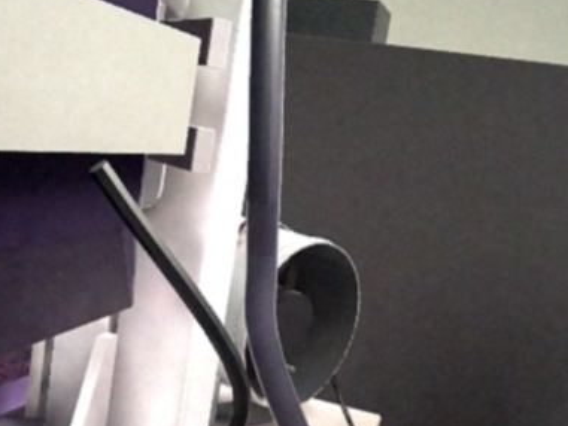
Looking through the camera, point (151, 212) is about 58 centimetres away.
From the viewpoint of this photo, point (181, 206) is 57 centimetres away.
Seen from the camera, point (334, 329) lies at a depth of 80 centimetres.
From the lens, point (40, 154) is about 36 centimetres away.
